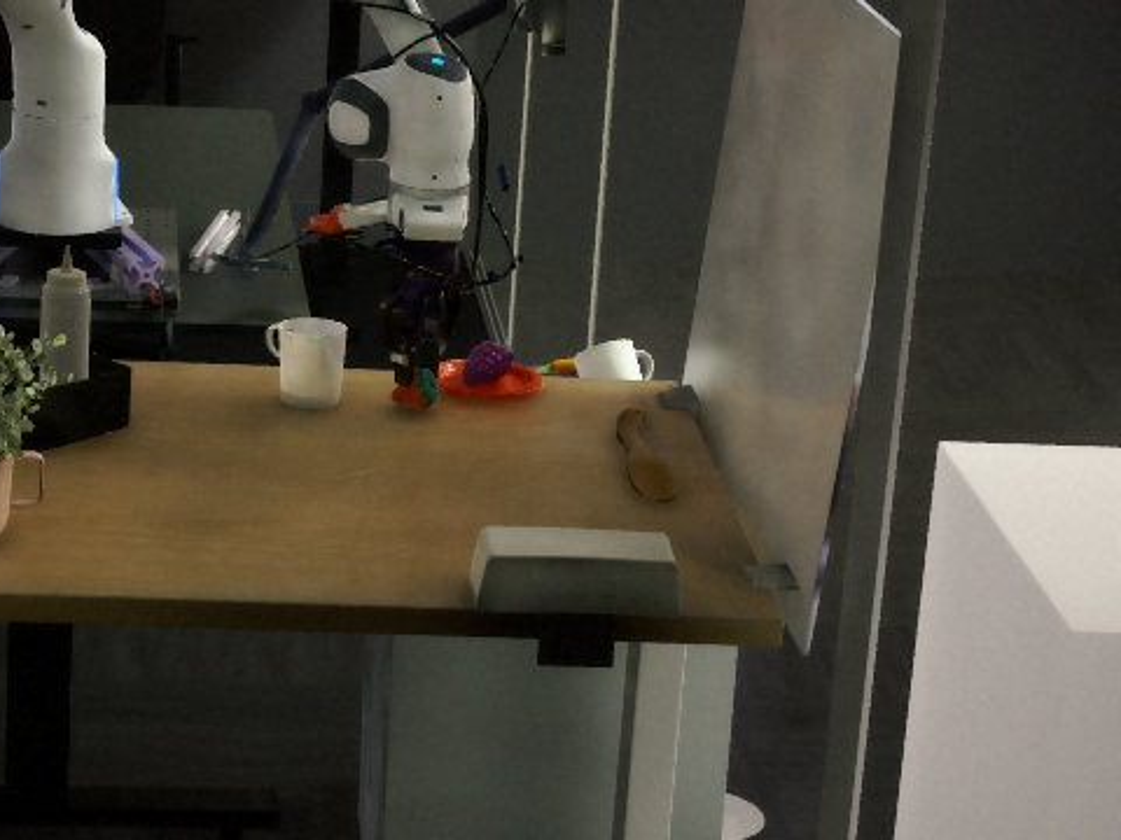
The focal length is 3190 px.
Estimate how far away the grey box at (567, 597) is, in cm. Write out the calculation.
Physical size ≈ 19.0 cm
Opposite edges: (474, 597), (681, 597)
Size in pixels = 681 - 474 = 207 px
Depth = focal length · physical size / size in pixels = 3190 · 19.0 / 207 = 292.8 cm
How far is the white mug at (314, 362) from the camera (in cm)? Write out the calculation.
Physical size ≈ 6.9 cm
Opposite edges: (280, 362), (343, 362)
Size in pixels = 343 - 280 = 63 px
Depth = focal length · physical size / size in pixels = 3190 · 6.9 / 63 = 349.4 cm
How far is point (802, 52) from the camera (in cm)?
322.1
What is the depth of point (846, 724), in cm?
287.9
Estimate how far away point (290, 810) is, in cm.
425.7
